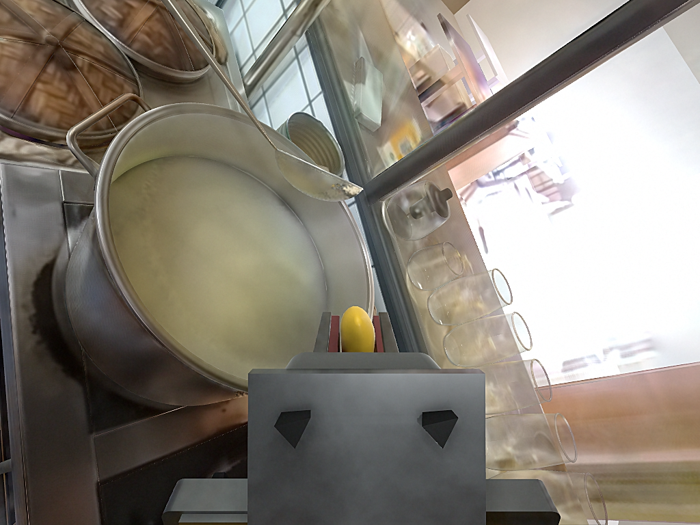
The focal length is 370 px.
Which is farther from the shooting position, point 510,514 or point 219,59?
point 219,59

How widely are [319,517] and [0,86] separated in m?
0.73

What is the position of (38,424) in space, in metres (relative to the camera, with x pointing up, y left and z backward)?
(-0.172, 0.332, -0.394)

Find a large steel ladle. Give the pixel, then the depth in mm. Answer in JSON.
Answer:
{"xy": [289, 165], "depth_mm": 383}

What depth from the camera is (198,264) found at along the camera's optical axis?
456 mm

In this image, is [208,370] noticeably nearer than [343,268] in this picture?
Yes

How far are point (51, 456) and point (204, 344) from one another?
189 millimetres

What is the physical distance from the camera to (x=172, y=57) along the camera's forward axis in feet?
2.55

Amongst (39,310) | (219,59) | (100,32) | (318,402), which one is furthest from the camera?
(219,59)

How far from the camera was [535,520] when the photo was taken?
0.212ft

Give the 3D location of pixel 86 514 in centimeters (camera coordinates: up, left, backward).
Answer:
(-26.8, 28.1, -39.3)

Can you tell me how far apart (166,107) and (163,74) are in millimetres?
485

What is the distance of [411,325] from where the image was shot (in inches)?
28.80

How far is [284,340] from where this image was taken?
50.4 cm

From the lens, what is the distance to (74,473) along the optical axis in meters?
0.40

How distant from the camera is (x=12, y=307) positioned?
0.41 m

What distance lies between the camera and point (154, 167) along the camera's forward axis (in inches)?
18.25

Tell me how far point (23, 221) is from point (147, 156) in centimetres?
17.3
